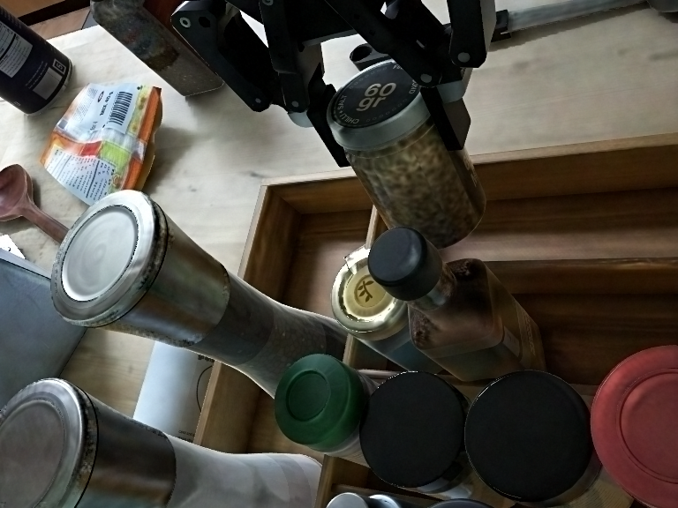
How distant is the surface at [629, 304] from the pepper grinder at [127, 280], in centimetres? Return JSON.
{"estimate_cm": 25.6}
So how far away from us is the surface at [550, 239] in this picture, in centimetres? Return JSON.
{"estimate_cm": 40.1}
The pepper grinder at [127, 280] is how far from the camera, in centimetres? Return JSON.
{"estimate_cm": 28.1}
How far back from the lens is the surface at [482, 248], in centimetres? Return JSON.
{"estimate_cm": 42.2}
